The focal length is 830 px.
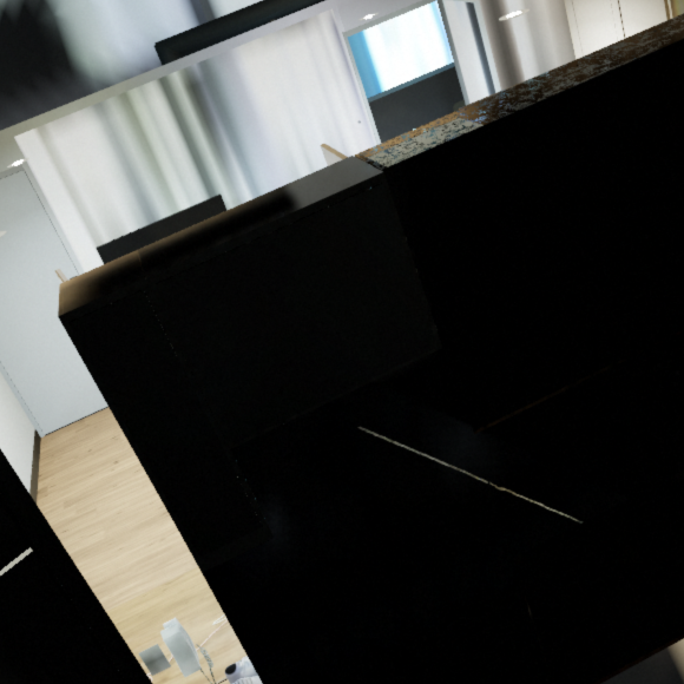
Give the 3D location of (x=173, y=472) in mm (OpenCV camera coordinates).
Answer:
(-516, 400, 2553)

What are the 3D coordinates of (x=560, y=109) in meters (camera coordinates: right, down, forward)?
(0.669, -0.713, 2.540)

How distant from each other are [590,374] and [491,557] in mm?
769

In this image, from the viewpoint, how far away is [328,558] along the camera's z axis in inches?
112.99

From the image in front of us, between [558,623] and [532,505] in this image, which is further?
[558,623]

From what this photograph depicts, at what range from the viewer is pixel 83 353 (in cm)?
234.3

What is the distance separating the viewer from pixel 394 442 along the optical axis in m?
2.801

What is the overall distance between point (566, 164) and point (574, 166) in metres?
0.032

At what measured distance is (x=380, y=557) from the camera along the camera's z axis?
9.630ft

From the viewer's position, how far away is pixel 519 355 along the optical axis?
9.265 feet

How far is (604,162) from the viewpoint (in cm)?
265.2

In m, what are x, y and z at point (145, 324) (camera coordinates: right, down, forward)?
(-0.558, -0.049, 2.358)

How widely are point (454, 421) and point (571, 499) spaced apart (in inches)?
24.96

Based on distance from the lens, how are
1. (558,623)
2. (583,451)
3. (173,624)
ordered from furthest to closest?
(558,623)
(583,451)
(173,624)

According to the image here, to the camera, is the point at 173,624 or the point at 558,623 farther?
the point at 558,623

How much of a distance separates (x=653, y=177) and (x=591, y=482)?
1.132 m

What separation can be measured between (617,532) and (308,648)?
127.5 cm

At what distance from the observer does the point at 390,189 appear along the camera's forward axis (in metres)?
2.471

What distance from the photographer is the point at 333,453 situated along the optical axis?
2723mm

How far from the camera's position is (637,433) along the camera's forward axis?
308.4 centimetres

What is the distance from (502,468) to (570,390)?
362 mm

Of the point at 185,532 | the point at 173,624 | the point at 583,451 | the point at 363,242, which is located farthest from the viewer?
the point at 583,451

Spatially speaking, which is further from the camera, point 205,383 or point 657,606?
point 657,606
